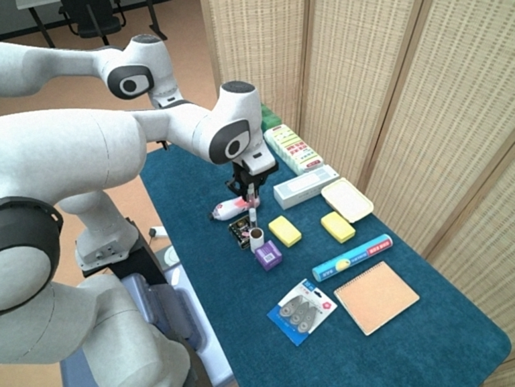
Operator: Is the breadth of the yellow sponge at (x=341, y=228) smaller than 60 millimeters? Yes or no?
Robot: no
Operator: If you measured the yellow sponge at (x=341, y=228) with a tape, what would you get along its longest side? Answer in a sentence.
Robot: Lengthwise, the yellow sponge at (x=341, y=228) comes in at around 116 millimeters.
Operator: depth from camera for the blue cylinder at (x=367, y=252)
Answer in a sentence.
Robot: The image puts the blue cylinder at (x=367, y=252) at a depth of 979 millimeters.
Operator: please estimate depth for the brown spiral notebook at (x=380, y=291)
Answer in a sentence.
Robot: Along the camera's viewing axis, the brown spiral notebook at (x=380, y=291) is 922 millimeters out.
